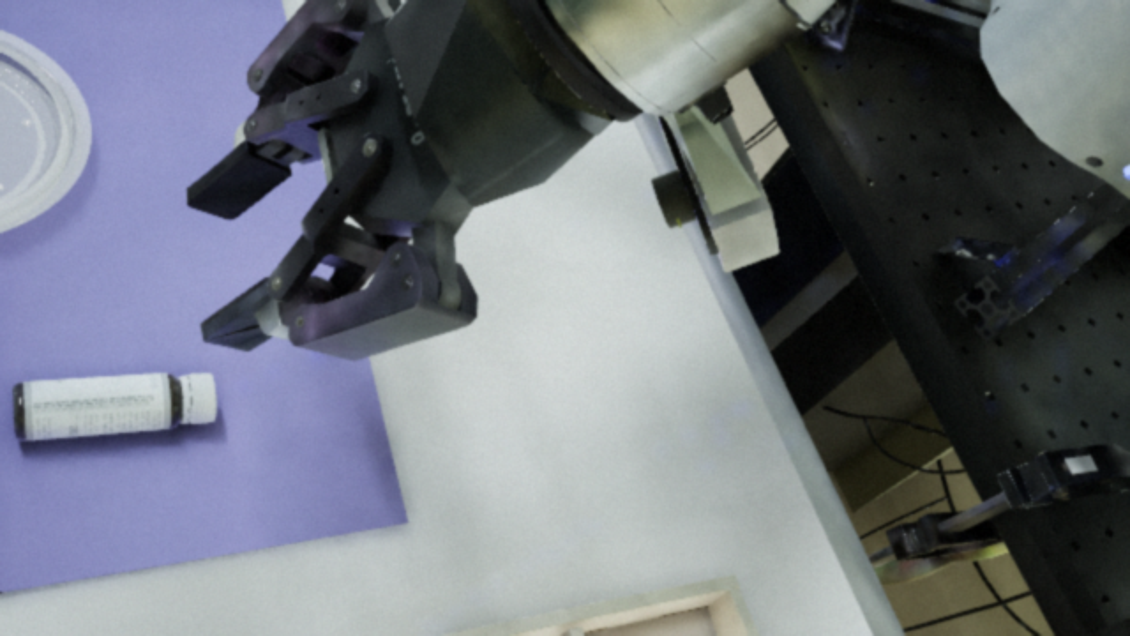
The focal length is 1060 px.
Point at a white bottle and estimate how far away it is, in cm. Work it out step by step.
Location: (60, 416)
Edge pixels: (96, 378), (99, 434)
Size in the image = √((99 - 96)² + (434 - 378)²) = 56 px
Actual size ≈ 2.4 cm
Depth = focal length · actual size / size in the image = 1060 · 2.4 / 56 = 45.4 cm
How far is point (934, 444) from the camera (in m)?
1.367
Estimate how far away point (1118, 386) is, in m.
0.649
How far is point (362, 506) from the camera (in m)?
0.480
